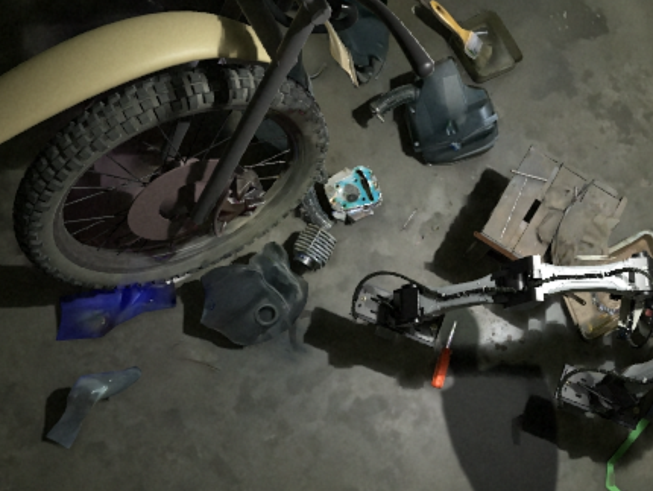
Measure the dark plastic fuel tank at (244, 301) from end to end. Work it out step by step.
Real span ≈ 27.3 cm
Edges: (200, 323), (299, 276)
Apparent span = sqrt((299 - 200)^2 + (323 - 276)^2) = 110 px
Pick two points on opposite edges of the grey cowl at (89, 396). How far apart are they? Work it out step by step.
Real span ≈ 23.4 cm
Edges: (48, 438), (116, 370)
Apparent span = sqrt((116 - 48)^2 + (438 - 370)^2) = 96 px
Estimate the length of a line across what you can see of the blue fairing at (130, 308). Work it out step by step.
Real span ≈ 27.3 cm
Edges: (60, 319), (176, 302)
Apparent span = sqrt((176 - 60)^2 + (319 - 302)^2) = 117 px
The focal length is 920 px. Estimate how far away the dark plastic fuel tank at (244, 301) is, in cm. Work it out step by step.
Depth = focal length * real span / apparent span = 920 * 27.3 / 110 = 228.3 cm
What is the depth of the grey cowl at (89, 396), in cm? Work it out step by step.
Depth = focal length * real span / apparent span = 920 * 23.4 / 96 = 224.2 cm
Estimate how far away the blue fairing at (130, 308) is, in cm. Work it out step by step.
Depth = focal length * real span / apparent span = 920 * 27.3 / 117 = 214.7 cm
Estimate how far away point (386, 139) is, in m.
2.510
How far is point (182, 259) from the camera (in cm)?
226.3
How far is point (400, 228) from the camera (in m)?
2.461
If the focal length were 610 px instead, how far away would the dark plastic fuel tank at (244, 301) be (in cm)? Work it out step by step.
Depth = focal length * real span / apparent span = 610 * 27.3 / 110 = 151.4 cm
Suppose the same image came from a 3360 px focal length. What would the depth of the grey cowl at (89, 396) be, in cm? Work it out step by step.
Depth = focal length * real span / apparent span = 3360 * 23.4 / 96 = 819.0 cm
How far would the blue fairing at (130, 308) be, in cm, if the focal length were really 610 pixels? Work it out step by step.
Depth = focal length * real span / apparent span = 610 * 27.3 / 117 = 142.3 cm
